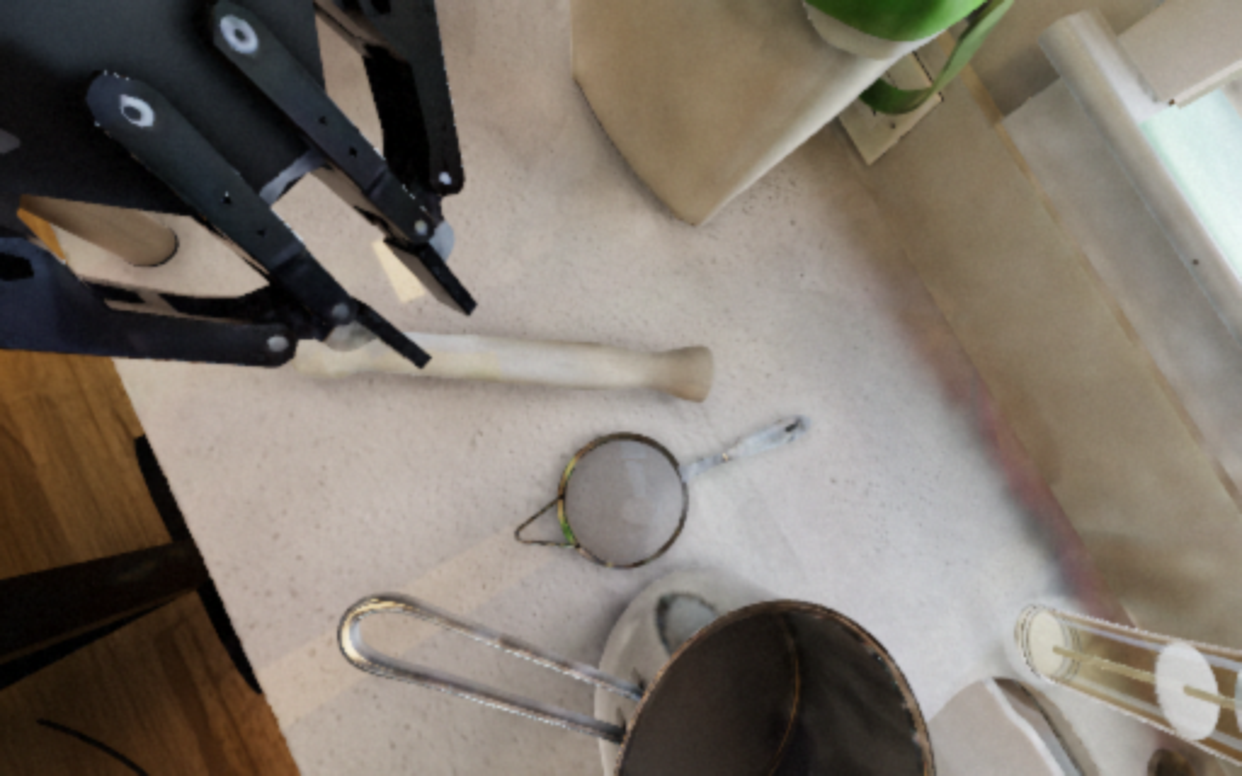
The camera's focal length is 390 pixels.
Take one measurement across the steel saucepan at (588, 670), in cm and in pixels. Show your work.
Real size ≈ 25.9 cm
Edge pixels: (362, 670), (901, 670)
Size in the image = 901 - 362 = 539 px
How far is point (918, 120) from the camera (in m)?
0.344
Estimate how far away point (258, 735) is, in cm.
92.3
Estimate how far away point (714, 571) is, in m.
0.278
